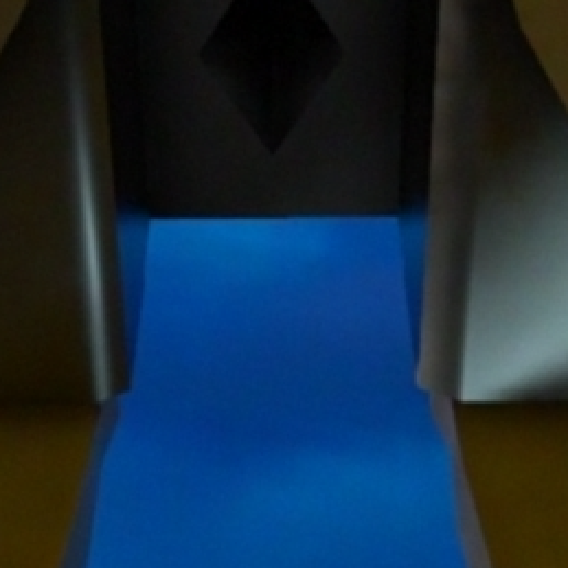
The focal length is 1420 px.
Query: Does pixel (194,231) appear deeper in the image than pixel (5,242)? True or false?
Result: True.
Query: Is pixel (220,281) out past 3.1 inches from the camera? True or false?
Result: True.
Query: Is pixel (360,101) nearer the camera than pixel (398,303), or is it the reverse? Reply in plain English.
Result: Pretty sure it's pixel (360,101).
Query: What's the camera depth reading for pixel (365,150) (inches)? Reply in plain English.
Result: 3.0 inches or so.
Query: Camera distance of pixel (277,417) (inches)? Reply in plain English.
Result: Looks like 5.5 inches.
